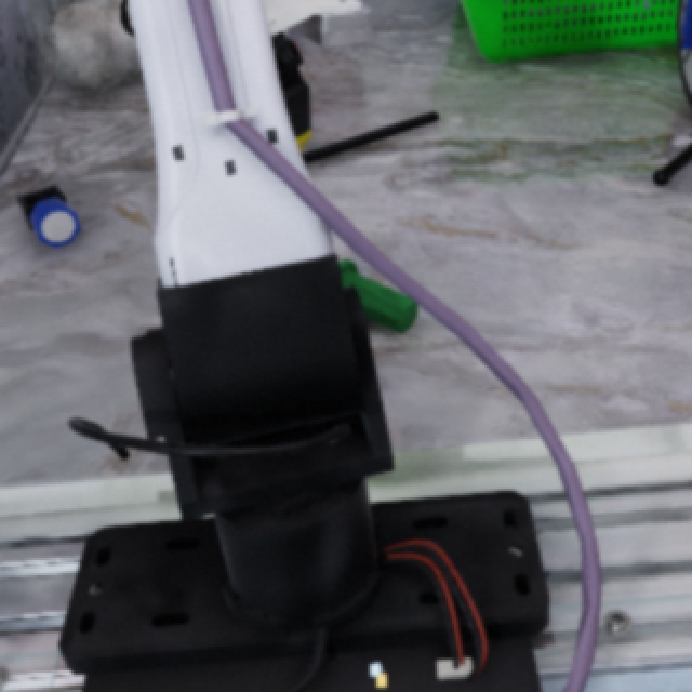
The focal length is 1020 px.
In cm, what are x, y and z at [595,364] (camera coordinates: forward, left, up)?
(55.2, -13.6, -0.9)

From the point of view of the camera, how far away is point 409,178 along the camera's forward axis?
73.2 centimetres

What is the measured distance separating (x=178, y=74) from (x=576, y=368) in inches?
11.49

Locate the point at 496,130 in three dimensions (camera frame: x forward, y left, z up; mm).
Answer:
(776, -117, 167)

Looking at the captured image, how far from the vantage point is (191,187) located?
0.357 metres

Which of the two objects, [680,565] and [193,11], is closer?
[193,11]

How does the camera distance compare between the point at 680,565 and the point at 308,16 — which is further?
the point at 308,16

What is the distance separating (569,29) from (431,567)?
1.887 feet

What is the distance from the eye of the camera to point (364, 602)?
424 mm

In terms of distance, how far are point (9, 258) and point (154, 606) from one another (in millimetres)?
344

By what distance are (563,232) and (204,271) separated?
35.3 centimetres

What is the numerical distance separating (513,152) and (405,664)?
0.437 meters

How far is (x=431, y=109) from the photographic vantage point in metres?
0.818

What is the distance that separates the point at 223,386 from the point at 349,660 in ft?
0.432

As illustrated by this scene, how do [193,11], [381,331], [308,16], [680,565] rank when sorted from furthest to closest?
[308,16], [381,331], [680,565], [193,11]

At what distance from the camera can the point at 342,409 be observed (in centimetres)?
38.8

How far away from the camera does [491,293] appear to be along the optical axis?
24.12 inches

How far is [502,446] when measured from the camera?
51.7cm

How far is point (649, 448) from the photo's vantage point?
0.520m

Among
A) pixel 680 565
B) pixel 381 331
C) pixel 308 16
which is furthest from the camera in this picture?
pixel 308 16

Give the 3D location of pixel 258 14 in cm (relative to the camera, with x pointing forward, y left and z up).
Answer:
(35.0, 3.1, 11.6)

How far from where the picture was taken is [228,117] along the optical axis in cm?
34.6
